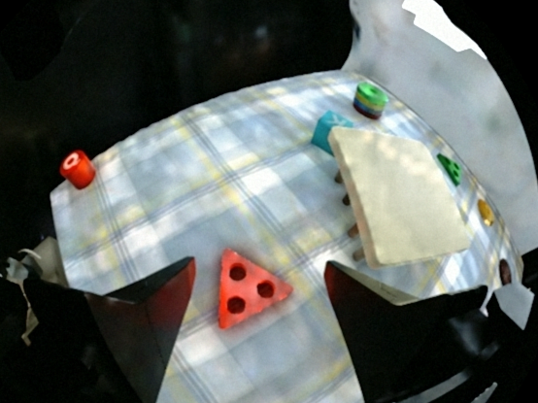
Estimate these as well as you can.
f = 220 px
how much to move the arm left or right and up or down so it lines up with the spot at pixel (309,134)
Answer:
57 mm to the right / 80 mm up
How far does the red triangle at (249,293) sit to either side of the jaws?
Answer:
6 mm to the left
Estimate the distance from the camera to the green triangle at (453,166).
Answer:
199 mm
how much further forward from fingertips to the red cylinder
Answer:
64 mm
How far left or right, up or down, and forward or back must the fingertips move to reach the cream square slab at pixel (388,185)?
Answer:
88 mm to the right / 42 mm up / 29 mm forward
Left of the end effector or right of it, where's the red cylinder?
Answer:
Left
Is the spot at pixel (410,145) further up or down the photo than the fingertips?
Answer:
Up
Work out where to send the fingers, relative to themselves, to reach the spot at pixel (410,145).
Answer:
137 mm to the right / 78 mm up / 65 mm forward
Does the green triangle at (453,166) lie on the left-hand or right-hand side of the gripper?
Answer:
Right
